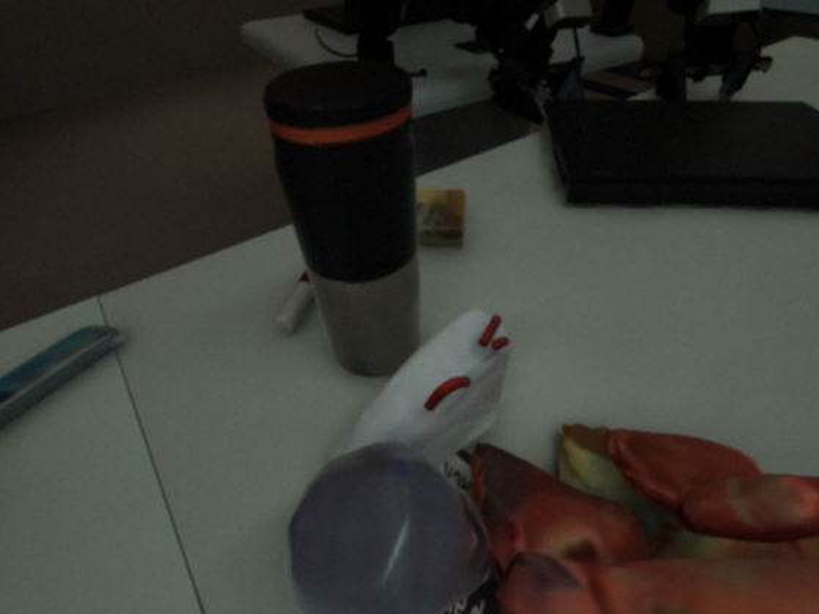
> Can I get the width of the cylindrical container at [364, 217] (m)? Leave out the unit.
0.066
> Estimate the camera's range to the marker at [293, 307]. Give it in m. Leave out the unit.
0.325
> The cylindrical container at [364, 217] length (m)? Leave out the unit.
0.177
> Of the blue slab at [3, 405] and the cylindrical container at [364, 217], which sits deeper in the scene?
blue slab
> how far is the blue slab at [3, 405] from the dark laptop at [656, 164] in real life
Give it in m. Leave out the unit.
0.610
